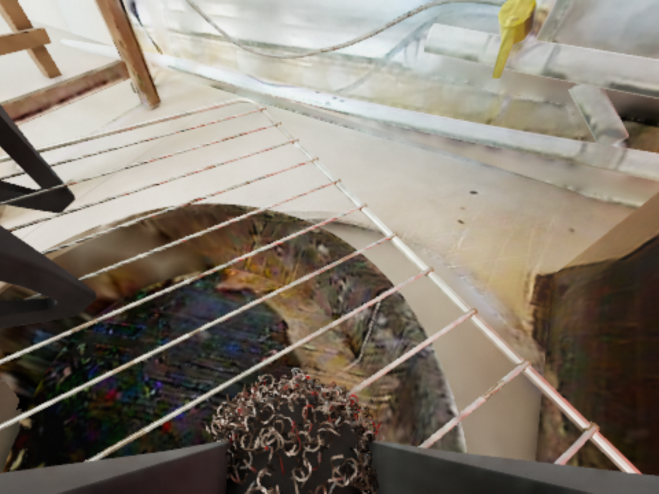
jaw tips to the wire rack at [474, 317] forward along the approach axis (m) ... 0.03
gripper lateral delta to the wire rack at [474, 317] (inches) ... right by 3
